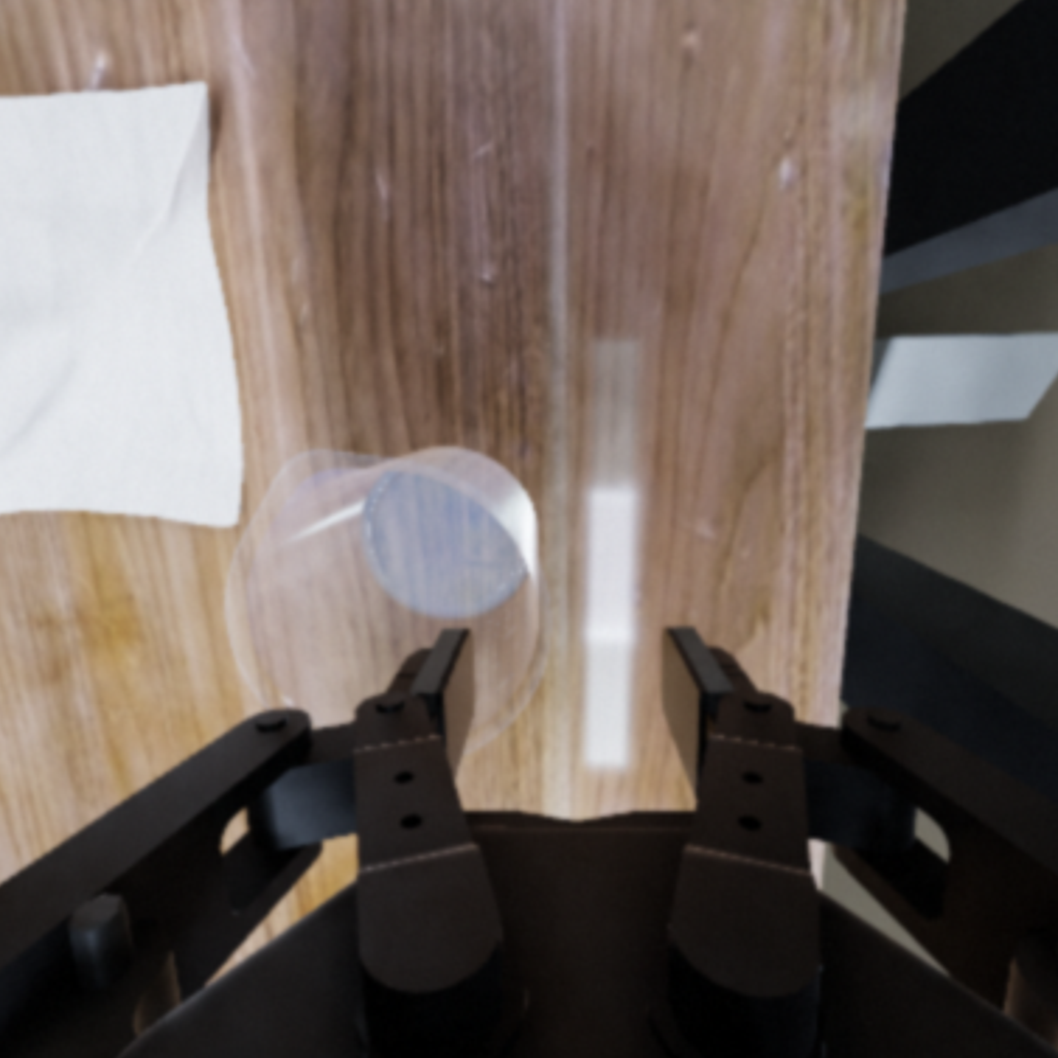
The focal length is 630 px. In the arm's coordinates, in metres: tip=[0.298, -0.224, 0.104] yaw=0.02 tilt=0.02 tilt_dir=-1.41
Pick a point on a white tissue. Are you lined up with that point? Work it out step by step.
White tissue: pixel (63, 284)
Where the gripper would land: (562, 563)
Error right in the image ≈ -0.175 m
Error up in the image ≈ 0.105 m
Image right, in the arm's axes = (cos(yaw), sin(yaw)) = (cos(0.02), sin(0.02)) = (1.000, 0.020)
Image up, in the arm's axes = (-sin(yaw), cos(yaw)) = (-0.020, 1.000)
Move = error right × image right + error up × image up = -0.175 × (1.000, 0.020) + 0.105 × (-0.020, 1.000) = (-0.177, 0.101) m
New position = tip + move = (0.298, -0.224) + (-0.177, 0.101) = (0.121, -0.123) m
Length of the move = √((-0.177)² + 0.101²) = 0.204 m
Lined up (within 0.02 m)? 0.204 ≥ 0.02, so no
